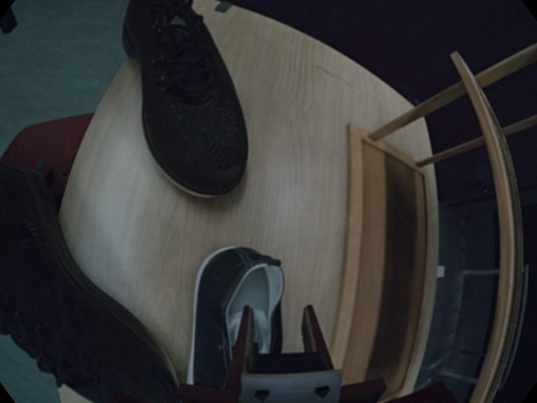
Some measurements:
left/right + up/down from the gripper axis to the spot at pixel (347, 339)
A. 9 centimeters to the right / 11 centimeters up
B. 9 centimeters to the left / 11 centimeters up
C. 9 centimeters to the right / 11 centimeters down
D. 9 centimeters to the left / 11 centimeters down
C.
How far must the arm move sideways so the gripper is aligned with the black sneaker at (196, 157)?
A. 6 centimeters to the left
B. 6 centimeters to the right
A.
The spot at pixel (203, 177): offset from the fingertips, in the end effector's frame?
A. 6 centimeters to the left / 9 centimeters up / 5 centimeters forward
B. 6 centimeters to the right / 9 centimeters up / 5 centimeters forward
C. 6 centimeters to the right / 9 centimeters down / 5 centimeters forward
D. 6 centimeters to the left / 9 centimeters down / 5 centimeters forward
A.
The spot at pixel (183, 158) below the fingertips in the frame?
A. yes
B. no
B.
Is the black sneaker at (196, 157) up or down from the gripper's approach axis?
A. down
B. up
B.
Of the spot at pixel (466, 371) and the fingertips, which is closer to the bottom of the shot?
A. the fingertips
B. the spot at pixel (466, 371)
B.
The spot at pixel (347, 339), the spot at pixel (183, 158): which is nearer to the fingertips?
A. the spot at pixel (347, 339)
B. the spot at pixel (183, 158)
B.
